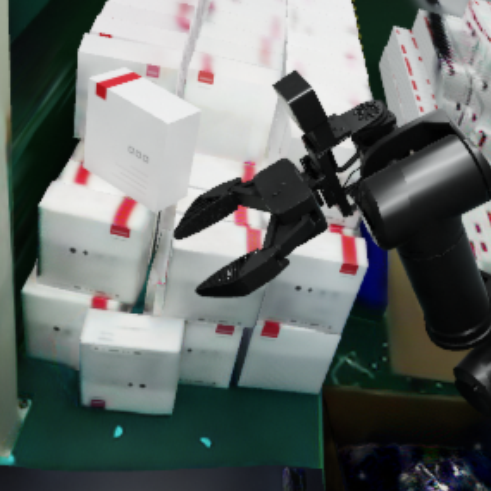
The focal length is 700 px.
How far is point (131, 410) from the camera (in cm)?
96.5
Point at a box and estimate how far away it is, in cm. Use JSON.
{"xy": [310, 350], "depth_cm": 101.7}
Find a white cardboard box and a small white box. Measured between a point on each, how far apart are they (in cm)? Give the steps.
White cardboard box: pixel (142, 166), depth ≈ 87.4 cm
Small white box: pixel (128, 357), depth ≈ 89.7 cm
Difference across the image ≈ 24.5 cm
Depth difference = 89.7 - 87.4 = 2.3 cm
Distance = sqrt(difference across the image^2 + depth difference^2) = sqrt(24.5^2 + 2.3^2) = 24.6 cm
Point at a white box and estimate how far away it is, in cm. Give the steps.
Pixel: (87, 231)
Edges: (37, 230), (149, 256)
Size in pixels = sqrt((149 - 37)^2 + (256 - 230)^2) = 115 px
True size ≈ 14.2 cm
Depth = focal length * true size / size in pixels = 700 * 14.2 / 115 = 86.4 cm
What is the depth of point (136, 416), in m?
0.97
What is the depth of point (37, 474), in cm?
85.1
